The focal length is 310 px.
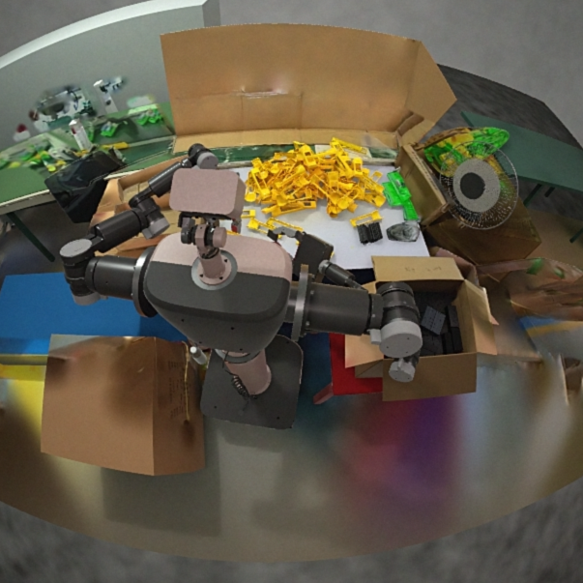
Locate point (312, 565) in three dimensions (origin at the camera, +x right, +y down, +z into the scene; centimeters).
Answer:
(13.1, 155.2, 128.5)

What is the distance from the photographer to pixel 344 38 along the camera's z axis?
1.157 metres

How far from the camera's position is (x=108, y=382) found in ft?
3.804

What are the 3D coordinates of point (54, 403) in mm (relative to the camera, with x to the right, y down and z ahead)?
(-1098, 520, 1086)

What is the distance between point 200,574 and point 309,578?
2.069 ft

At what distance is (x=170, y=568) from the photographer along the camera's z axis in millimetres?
1206

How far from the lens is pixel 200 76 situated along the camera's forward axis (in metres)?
1.285

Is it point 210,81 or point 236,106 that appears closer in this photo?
point 210,81

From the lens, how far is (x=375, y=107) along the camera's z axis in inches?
59.21

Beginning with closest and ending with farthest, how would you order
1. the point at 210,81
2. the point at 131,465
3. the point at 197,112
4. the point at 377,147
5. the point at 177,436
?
the point at 131,465 < the point at 177,436 < the point at 210,81 < the point at 197,112 < the point at 377,147

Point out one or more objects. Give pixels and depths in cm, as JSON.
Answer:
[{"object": "brown carton", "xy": [129, 422], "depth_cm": 109.1}, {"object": "cardboard carton", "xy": [273, 60], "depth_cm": 125.3}]

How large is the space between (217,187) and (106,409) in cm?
115.5

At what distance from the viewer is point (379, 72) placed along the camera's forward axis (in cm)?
131.7

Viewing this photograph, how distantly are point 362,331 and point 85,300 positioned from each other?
684mm

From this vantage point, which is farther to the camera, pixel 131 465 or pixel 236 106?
pixel 236 106

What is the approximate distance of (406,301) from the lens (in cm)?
63.8

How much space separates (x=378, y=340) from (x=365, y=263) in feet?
2.397

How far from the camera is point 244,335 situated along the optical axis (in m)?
0.629
